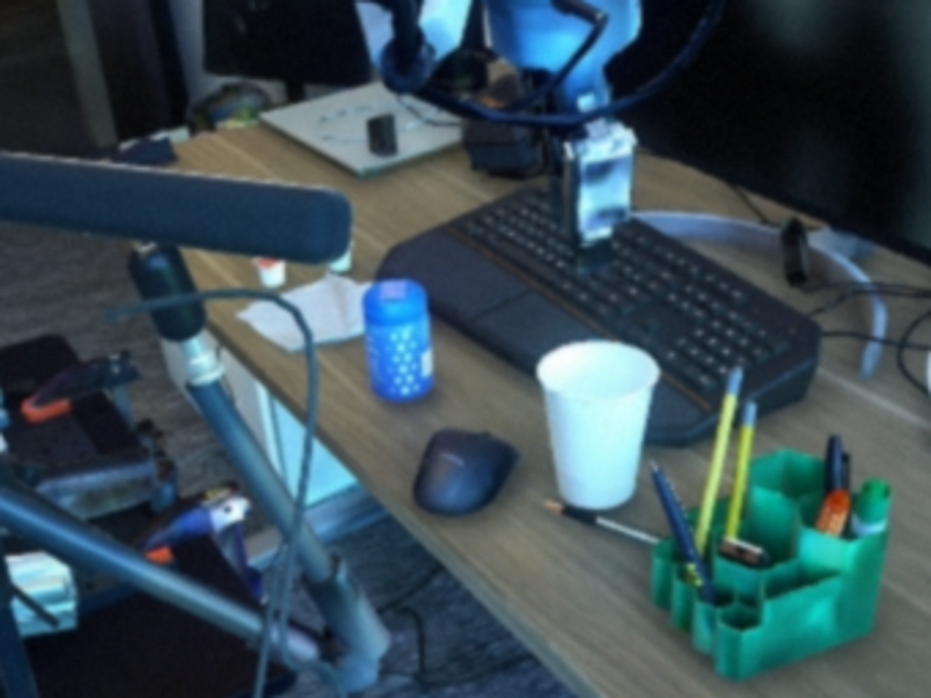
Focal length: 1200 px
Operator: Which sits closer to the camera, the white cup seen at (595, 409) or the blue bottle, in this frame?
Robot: Pretty sure it's the white cup.
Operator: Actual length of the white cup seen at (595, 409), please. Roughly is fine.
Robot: 13 cm, roughly.
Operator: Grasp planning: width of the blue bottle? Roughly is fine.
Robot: About 6 cm.
